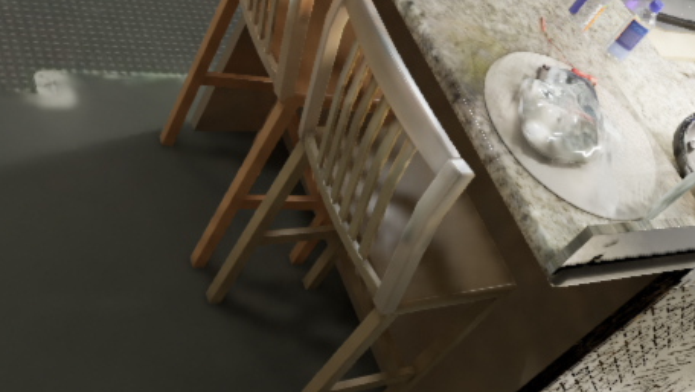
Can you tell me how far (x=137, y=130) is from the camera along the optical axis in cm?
263.4

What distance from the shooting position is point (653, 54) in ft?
7.740

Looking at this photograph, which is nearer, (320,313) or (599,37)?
(599,37)

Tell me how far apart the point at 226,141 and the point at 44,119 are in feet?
1.752

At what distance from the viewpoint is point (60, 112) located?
8.363 ft

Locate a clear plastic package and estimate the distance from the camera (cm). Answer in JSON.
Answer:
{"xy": [576, 121], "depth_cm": 167.5}

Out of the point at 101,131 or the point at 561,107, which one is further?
the point at 101,131

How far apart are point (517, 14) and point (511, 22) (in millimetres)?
45

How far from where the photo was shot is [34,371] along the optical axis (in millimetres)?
2052

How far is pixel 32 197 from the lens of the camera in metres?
2.335

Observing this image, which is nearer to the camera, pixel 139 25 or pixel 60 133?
pixel 60 133

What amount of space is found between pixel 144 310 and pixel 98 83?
30.83 inches

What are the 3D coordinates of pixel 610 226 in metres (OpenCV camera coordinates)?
(0.424, 0.049, 1.400)

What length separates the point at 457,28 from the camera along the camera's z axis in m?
1.762

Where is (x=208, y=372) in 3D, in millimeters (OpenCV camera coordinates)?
(-351, 446, 2240)

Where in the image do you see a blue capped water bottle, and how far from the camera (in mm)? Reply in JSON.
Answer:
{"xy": [619, 46], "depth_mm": 2199}

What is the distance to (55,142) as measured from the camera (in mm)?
2476

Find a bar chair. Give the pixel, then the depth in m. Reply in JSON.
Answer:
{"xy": [273, 12], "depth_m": 1.869}

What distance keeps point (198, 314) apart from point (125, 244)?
0.891 feet

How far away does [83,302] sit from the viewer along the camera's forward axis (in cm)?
221.1
